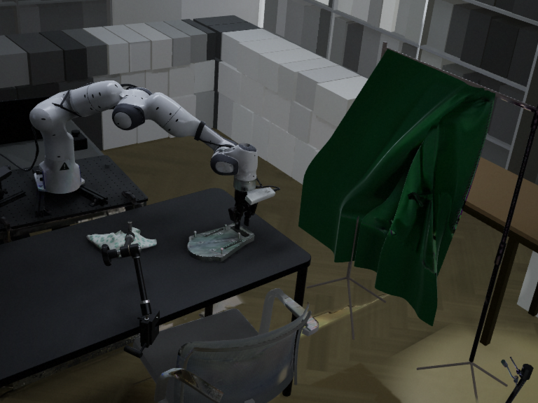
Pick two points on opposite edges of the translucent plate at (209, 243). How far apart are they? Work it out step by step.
Real span ≈ 28.0 cm
Edge pixels: (187, 250), (254, 236)
Span in pixels = sqrt((254 - 187)^2 + (250 - 236)^2) = 68 px
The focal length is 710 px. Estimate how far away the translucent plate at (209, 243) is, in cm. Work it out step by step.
Distance from the camera = focal length * real span / span in pixels = 710 * 28.0 / 68 = 292.4 cm
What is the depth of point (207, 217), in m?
2.989
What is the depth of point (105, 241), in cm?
267.8
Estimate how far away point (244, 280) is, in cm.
263.6
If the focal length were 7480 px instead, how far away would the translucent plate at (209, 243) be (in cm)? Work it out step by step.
Distance from the camera = focal length * real span / span in pixels = 7480 * 28.0 / 68 = 3080.0 cm
